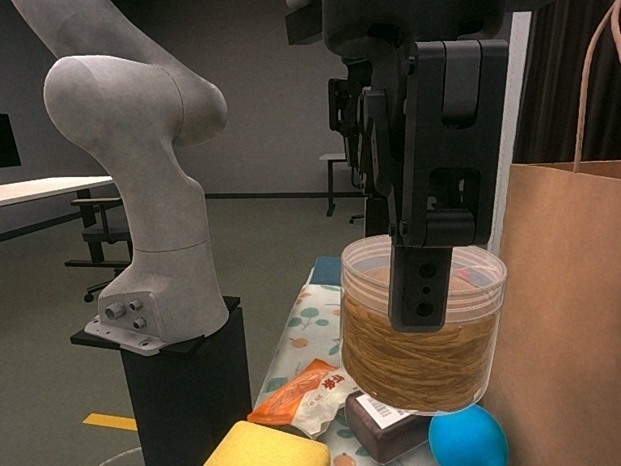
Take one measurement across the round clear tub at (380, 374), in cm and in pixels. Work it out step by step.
True size ≈ 7.5 cm
Edge pixels: (339, 343), (491, 364)
Size in the image = √((491 - 339)² + (364 - 343)²) = 153 px
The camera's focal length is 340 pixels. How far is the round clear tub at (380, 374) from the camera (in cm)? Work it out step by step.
Depth = focal length · true size / size in the image = 340 · 7.5 / 153 = 16.7 cm
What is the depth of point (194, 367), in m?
0.497
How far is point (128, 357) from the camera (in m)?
0.524
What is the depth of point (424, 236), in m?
0.104
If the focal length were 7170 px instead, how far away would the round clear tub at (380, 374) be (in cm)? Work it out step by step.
Depth = focal length · true size / size in the image = 7170 · 7.5 / 153 = 351.5 cm
